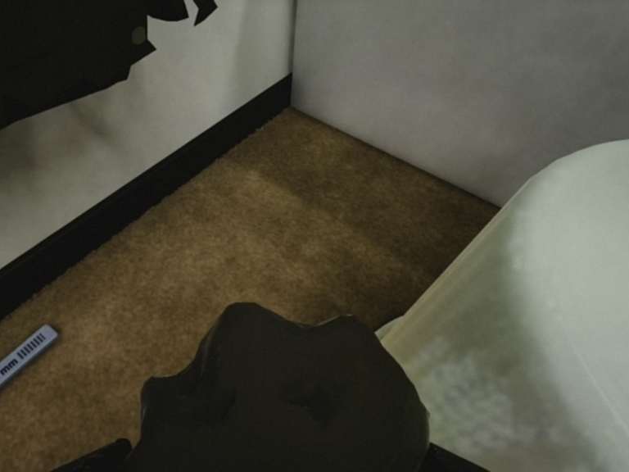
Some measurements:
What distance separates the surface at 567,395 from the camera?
About 11.8 cm.
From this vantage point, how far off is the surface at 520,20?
About 38.3 cm.
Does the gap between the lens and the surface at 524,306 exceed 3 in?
Yes.
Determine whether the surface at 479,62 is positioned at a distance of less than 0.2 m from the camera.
No.
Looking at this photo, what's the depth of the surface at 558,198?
About 16.3 cm.
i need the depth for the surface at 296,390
About 7.6 cm.
